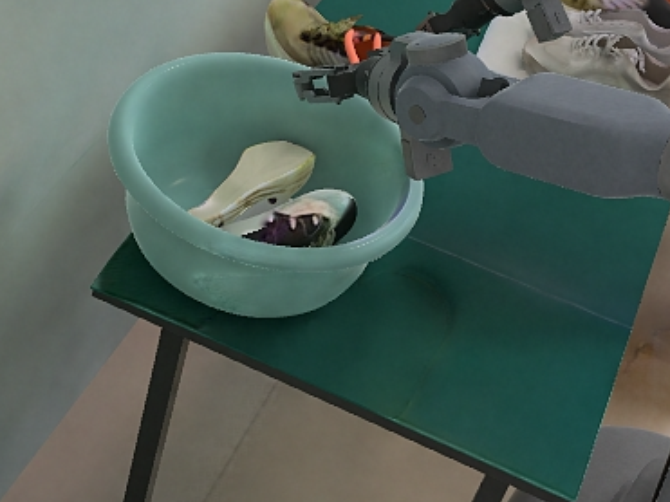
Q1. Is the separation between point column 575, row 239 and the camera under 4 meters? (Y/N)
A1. Y.

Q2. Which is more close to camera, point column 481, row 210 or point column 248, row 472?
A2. point column 481, row 210

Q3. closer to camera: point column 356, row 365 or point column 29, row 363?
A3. point column 356, row 365

